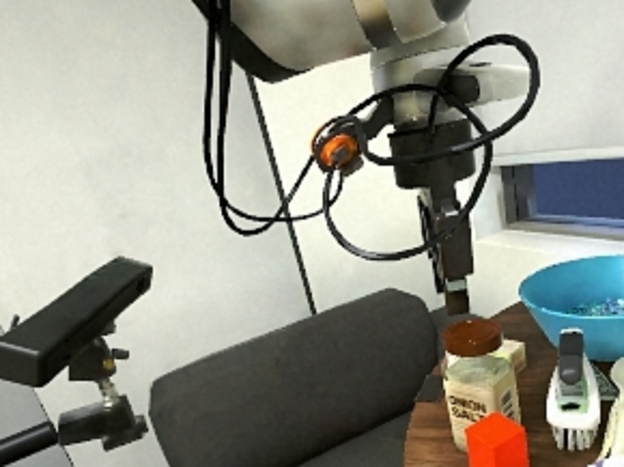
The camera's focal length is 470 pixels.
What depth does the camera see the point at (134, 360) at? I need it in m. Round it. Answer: 1.6
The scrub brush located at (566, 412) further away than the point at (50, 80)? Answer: no
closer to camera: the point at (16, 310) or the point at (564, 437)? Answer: point at (564, 437)
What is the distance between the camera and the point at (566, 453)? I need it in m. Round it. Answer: 0.3
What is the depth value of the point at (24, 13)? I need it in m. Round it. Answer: 1.5
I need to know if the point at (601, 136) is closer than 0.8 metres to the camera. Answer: no
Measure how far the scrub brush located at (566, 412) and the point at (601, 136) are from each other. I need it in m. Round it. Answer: 1.1
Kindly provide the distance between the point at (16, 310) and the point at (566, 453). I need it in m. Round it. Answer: 1.6
